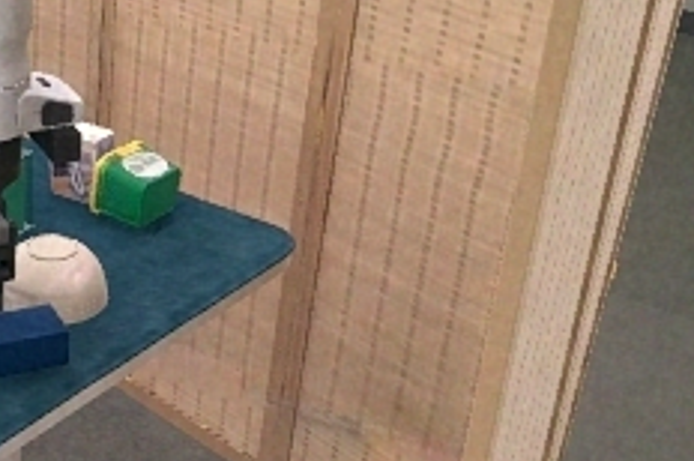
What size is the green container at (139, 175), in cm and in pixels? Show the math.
True size ≈ 10.3 cm
Edges: (96, 168), (176, 197)
Size in pixels = √((176 − 96)² + (197 − 168)²) = 85 px
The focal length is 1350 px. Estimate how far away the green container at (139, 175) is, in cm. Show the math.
Distance from the camera = focal length × true size / size in pixels = 1350 × 10.3 / 85 = 163.6 cm
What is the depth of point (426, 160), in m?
1.906
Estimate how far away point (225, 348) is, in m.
2.355
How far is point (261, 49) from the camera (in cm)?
209.3
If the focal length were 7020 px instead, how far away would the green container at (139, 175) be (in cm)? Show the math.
Distance from the camera = focal length × true size / size in pixels = 7020 × 10.3 / 85 = 850.7 cm
